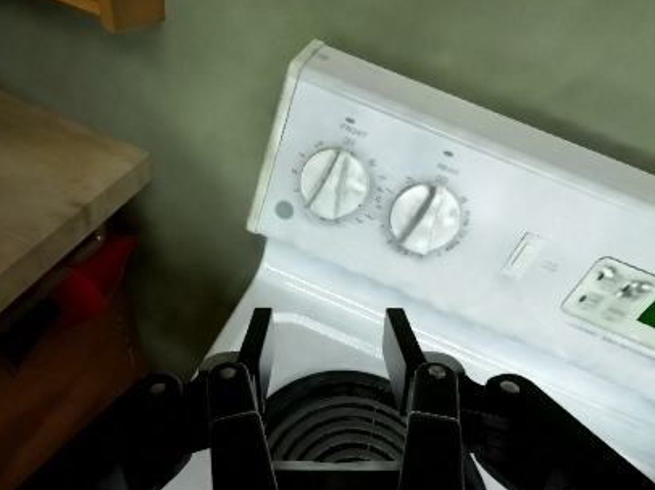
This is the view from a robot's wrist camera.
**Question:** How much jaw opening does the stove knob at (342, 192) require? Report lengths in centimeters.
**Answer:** Approx. 5.1 centimeters.

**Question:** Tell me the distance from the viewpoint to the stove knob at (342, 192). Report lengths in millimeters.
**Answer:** Approx. 283 millimeters.

